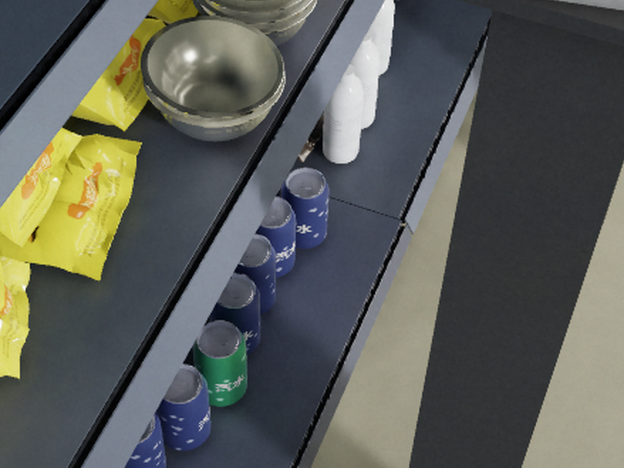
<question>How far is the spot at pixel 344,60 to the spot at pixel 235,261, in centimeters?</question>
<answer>approx. 29.7 centimeters</answer>
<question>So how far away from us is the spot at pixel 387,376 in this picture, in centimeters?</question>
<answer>approx. 177.4 centimeters</answer>
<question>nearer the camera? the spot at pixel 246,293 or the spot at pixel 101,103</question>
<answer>the spot at pixel 101,103</answer>
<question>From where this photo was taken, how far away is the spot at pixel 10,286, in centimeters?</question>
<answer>approx. 100.3 centimeters</answer>
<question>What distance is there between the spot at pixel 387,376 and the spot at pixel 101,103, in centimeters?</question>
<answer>approx. 78.0 centimeters</answer>
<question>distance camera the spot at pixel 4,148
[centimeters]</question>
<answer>approx. 65.0 centimeters</answer>
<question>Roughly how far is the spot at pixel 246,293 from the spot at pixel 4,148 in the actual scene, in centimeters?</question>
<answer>approx. 88.0 centimeters</answer>
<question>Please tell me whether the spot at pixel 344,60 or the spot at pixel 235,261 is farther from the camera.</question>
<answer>the spot at pixel 344,60</answer>
